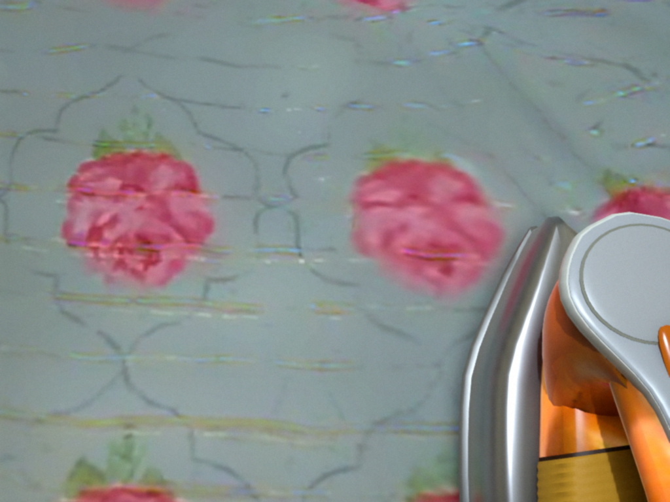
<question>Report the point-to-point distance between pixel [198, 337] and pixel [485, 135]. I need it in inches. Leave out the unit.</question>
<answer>7.1</answer>
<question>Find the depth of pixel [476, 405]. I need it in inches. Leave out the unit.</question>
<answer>11.3</answer>
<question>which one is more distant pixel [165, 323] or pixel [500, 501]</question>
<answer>pixel [165, 323]</answer>
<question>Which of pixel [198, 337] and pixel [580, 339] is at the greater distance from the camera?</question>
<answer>pixel [198, 337]</answer>
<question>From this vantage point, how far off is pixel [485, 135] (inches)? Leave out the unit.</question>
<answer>14.2</answer>
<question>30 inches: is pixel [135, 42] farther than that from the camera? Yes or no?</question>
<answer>No</answer>
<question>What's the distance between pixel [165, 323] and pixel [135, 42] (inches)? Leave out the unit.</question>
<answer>6.5</answer>
